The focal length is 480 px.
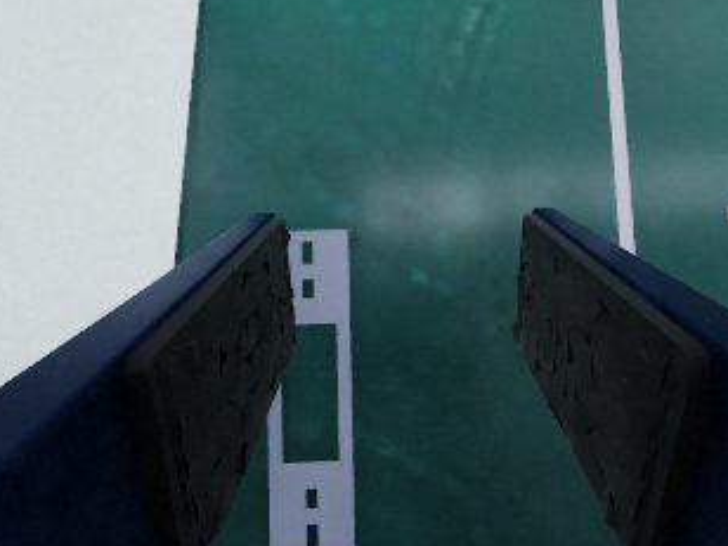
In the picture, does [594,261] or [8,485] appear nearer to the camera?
[8,485]

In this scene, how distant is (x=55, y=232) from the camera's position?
0.127m

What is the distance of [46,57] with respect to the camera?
0.423ft

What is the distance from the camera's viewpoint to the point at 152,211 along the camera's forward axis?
0.127m

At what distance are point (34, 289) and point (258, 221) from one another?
81 millimetres

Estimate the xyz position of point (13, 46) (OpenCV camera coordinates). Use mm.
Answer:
(-90, -59, 129)

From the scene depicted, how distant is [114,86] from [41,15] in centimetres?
2.6

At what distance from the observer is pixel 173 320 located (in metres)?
0.047

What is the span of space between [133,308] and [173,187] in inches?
3.45

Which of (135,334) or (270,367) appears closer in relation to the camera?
(135,334)

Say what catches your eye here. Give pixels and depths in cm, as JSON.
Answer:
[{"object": "flat rectangular faceplate", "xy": [327, 244], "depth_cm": 12.6}]

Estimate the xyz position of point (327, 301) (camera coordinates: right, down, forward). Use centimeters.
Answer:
(-0.9, 0.7, 12.6)

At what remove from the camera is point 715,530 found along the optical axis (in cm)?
3.6

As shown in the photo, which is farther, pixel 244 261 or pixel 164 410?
pixel 244 261

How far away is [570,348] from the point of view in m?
0.061

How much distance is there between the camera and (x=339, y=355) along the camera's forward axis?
12.5 centimetres

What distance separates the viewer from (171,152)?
0.127m

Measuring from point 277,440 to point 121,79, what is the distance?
4.02 inches
